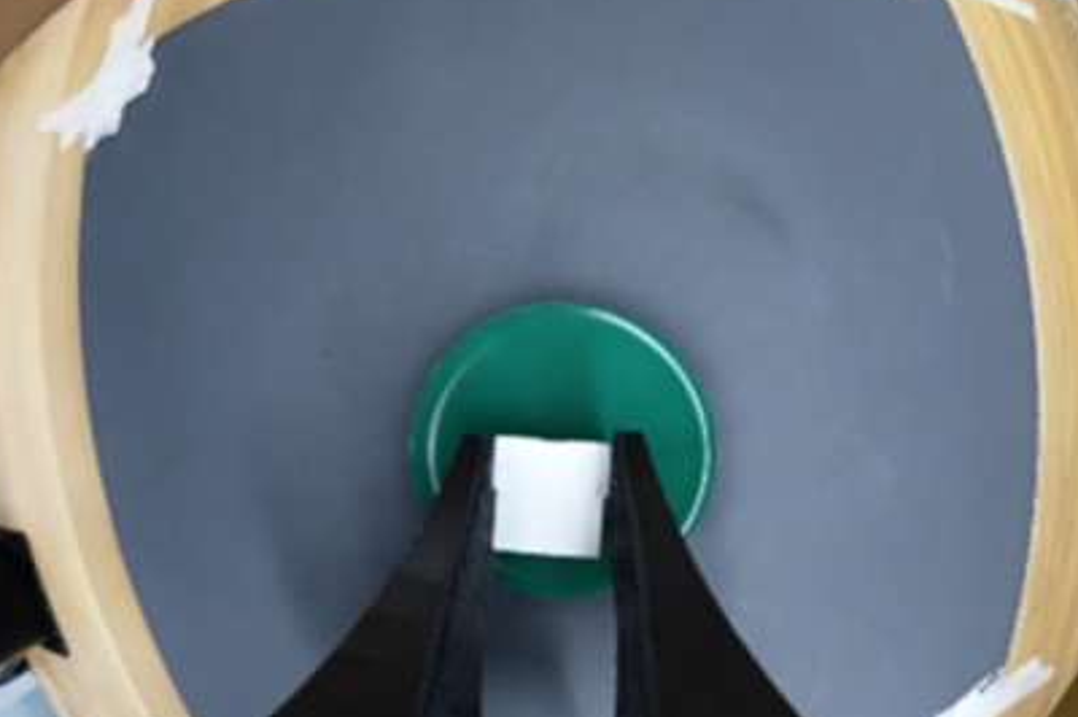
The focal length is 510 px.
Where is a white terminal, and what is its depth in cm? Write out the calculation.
Position in the image: (548, 475)
Opposite edges: (497, 493), (603, 500)
Size in pixels = √((603 − 497)² + (500 − 493)²) = 106 px
Real size ≈ 2.2 cm
Depth = focal length × real size / size in pixels = 510 × 2.2 / 106 = 10.6 cm
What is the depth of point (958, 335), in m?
0.145
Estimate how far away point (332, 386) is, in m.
0.146
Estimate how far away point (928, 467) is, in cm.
14.6
